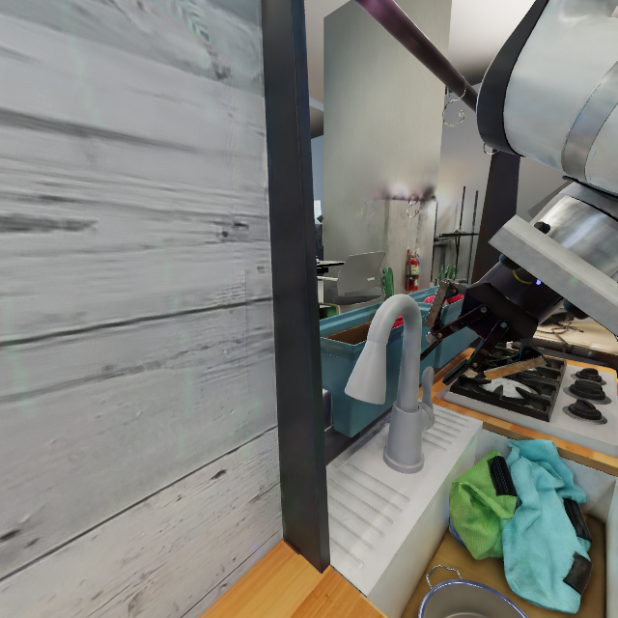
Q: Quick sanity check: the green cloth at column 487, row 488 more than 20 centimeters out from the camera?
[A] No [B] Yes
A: B
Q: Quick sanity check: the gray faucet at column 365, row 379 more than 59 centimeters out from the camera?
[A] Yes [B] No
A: B
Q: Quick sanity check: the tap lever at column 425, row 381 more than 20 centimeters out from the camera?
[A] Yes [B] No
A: A
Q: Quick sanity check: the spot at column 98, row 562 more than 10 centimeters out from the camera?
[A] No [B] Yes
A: B
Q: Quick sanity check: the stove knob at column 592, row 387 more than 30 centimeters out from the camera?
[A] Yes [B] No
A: A
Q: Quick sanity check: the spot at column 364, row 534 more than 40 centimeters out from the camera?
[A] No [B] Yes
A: A
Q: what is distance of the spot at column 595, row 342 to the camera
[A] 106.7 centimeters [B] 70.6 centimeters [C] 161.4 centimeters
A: A
